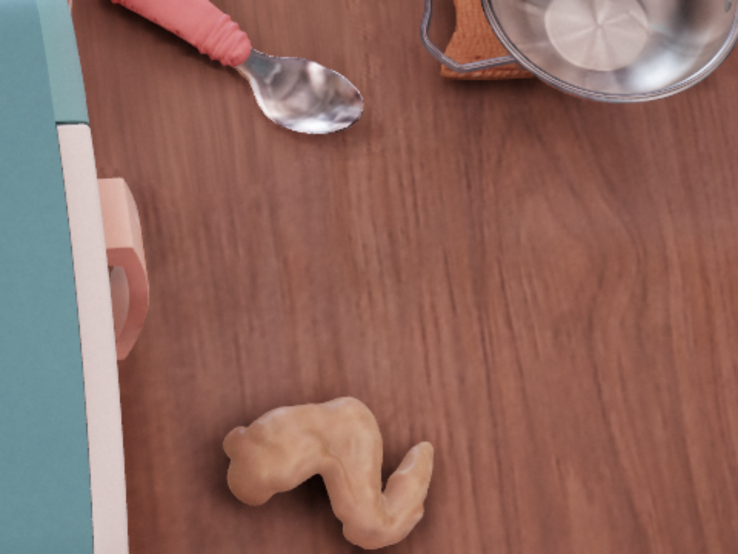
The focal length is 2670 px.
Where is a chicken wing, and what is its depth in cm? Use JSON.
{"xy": [300, 433], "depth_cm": 93.8}
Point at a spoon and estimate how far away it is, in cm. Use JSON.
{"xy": [332, 108], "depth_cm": 101.2}
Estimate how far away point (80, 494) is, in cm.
78.7
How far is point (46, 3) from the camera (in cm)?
85.6
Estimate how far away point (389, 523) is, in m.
0.937
